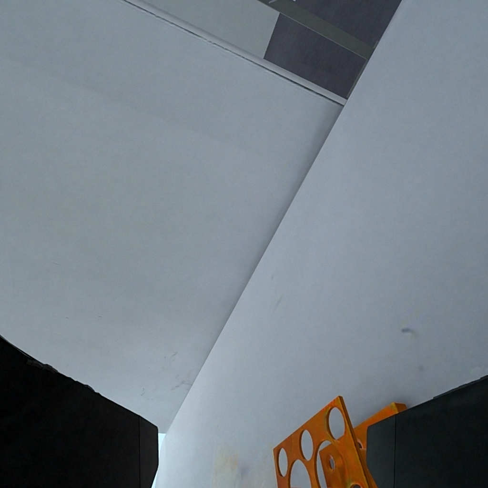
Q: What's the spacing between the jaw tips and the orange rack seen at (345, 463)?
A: approx. 4.8 inches
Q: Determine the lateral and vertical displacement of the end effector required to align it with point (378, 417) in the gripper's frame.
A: right 3.6 inches / down 3.0 inches
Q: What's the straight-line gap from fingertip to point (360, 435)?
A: approx. 7.0 inches
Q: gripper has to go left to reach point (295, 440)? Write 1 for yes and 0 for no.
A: 0
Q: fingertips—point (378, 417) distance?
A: approx. 6.5 inches
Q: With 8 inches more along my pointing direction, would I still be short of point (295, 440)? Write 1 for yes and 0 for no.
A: 0
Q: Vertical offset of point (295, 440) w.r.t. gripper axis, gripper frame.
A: down 3.8 inches
